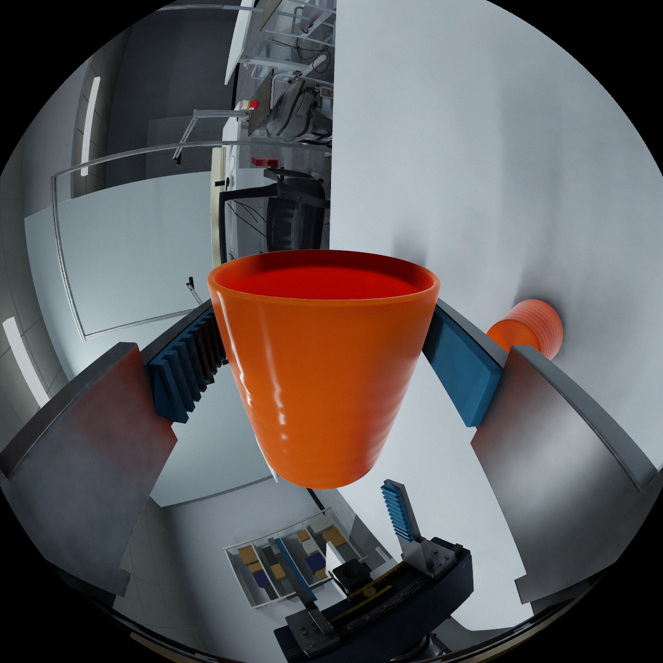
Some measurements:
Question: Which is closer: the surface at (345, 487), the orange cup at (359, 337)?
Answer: the orange cup at (359, 337)

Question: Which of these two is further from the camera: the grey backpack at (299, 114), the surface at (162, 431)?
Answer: the grey backpack at (299, 114)

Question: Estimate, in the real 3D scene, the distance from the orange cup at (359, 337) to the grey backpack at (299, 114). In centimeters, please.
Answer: ~125cm

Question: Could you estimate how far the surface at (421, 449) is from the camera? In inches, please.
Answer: ~15in

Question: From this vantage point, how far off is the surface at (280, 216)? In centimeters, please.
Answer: ~107cm

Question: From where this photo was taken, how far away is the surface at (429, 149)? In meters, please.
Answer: ~0.25m

